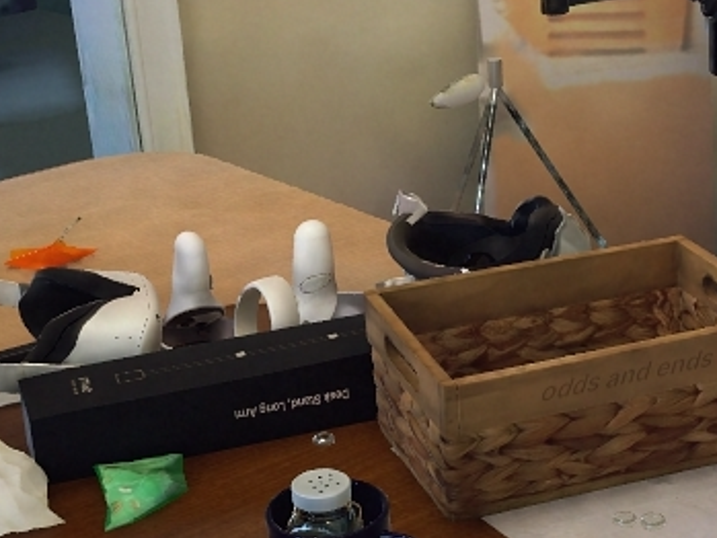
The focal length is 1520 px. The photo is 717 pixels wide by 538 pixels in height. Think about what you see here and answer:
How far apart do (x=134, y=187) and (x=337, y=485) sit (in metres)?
1.08

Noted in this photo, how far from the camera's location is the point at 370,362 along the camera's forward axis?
51.84 inches

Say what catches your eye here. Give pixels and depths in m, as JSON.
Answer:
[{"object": "black long box", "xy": [134, 419], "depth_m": 1.270}, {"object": "brown wicker wooden box", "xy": [578, 335], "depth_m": 1.346}]

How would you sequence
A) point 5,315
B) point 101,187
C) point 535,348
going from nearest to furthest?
1. point 535,348
2. point 5,315
3. point 101,187

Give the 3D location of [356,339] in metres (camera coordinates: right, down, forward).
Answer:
(-0.002, 0.062, 1.337)

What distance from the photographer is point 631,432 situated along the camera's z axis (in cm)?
118.2

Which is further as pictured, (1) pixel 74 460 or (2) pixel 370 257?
(2) pixel 370 257

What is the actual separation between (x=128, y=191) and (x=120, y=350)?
68.3 centimetres

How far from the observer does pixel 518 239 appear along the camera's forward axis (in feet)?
4.98

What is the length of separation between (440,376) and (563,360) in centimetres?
9.4

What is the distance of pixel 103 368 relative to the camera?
1.32 meters

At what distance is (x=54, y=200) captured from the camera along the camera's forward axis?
6.549ft

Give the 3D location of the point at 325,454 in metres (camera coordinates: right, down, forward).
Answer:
(-0.028, 0.156, 1.286)

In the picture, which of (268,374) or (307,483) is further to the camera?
(268,374)

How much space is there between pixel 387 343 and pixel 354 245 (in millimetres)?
521

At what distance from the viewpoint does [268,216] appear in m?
1.88

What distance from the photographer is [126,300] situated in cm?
139.6

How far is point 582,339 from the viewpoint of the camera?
134.9cm
